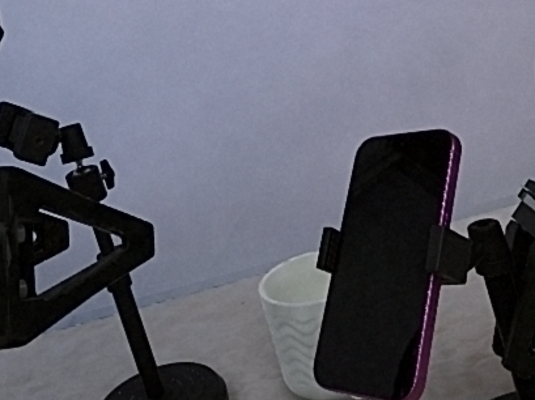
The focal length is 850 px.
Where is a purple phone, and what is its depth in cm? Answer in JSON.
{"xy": [372, 275], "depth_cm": 46.2}
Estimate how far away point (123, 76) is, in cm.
92.3
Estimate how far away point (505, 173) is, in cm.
93.5
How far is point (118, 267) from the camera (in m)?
0.355
